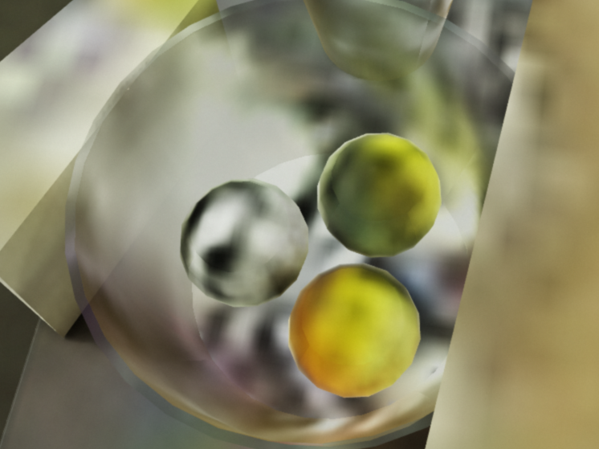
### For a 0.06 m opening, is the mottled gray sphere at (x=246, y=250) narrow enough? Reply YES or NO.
YES

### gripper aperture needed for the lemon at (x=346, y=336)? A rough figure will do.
0.04 m

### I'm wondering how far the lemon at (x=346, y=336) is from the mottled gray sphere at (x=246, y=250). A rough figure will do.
0.04 m

